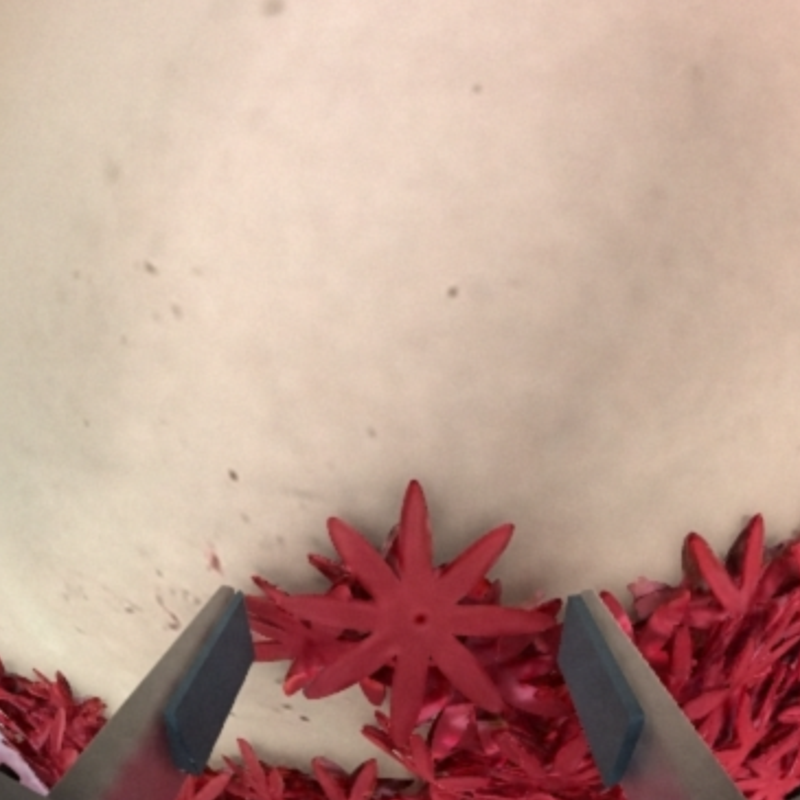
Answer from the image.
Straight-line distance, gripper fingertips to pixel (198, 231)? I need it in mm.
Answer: Roughly 111 millimetres.
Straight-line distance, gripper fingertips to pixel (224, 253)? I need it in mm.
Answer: Roughly 103 millimetres.
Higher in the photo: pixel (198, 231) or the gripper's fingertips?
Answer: Pixel (198, 231).
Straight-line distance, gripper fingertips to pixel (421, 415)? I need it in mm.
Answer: Roughly 55 millimetres.
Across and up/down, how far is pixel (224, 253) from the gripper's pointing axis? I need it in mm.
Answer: Left by 45 millimetres, then up by 91 millimetres.
